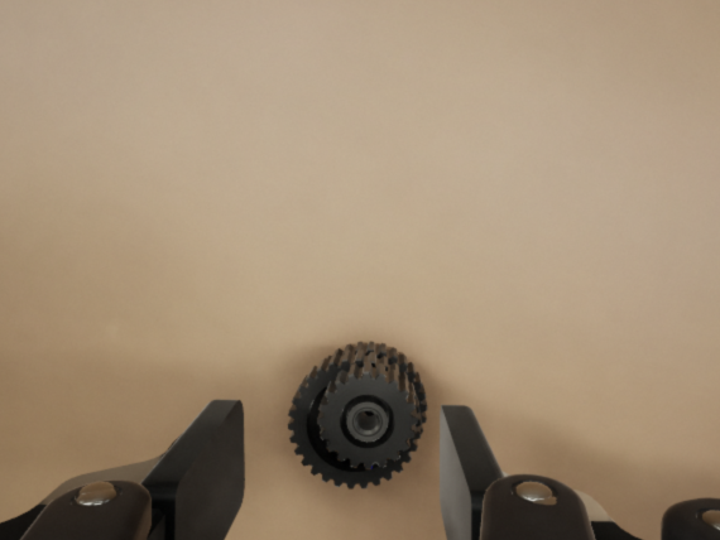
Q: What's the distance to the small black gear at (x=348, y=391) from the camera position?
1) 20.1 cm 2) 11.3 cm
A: 2
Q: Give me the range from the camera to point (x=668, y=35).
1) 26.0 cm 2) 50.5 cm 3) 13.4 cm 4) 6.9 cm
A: 3
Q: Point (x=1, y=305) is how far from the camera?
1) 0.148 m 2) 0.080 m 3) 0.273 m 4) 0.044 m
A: 1
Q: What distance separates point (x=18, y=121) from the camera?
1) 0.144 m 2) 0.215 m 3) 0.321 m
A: 1
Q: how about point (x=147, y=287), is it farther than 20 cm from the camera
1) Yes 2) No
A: 2
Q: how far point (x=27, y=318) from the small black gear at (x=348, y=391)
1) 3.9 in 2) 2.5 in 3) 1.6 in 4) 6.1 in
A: 1
